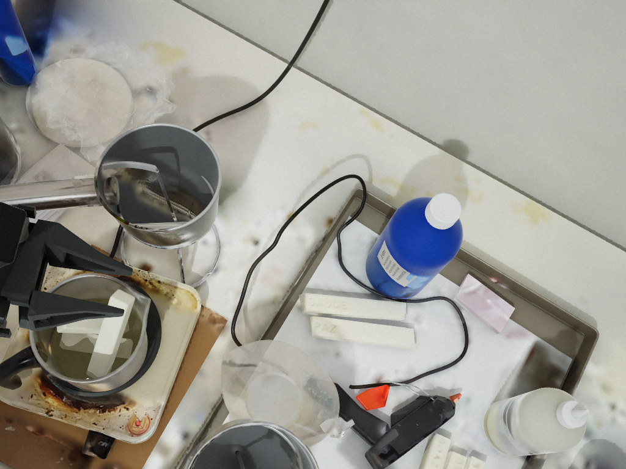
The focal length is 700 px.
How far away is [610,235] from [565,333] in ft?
0.629

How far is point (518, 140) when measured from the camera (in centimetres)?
102.4

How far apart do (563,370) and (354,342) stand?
303mm

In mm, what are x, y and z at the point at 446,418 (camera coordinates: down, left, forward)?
(242, -175, 924)

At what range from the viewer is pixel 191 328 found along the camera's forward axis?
911 millimetres

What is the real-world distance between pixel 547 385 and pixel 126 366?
0.579m

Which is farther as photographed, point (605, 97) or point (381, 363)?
point (381, 363)

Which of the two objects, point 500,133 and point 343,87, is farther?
point 343,87

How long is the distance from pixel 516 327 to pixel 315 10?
53.9 cm

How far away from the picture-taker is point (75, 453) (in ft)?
2.867

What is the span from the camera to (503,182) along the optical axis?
1.129m

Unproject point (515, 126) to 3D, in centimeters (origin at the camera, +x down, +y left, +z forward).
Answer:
(-15.4, -28.8, 100.3)

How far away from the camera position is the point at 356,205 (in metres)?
1.049

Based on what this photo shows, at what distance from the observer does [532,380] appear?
987 mm

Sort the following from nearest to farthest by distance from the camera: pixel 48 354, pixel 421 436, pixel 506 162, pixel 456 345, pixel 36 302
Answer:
pixel 36 302 < pixel 48 354 < pixel 421 436 < pixel 456 345 < pixel 506 162

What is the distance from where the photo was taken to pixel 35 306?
1.834 ft

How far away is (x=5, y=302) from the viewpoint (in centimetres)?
58.6
